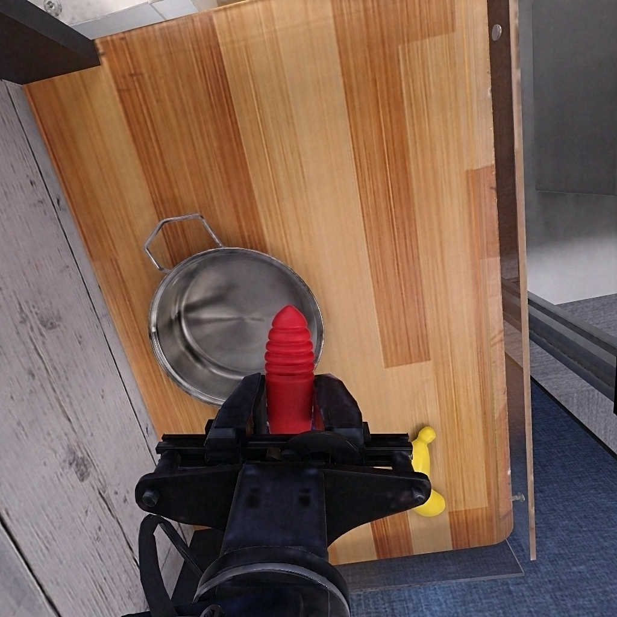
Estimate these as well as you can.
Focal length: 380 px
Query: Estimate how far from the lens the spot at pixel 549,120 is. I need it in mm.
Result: 480 millimetres
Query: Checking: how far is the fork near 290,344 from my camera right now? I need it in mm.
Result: 176 millimetres
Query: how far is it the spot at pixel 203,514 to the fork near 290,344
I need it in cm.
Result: 7.5 centimetres
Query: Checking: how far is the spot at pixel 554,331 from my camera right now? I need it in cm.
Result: 45.1 centimetres
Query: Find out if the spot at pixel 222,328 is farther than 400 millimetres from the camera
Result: no
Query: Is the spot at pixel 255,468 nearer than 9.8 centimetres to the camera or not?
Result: no
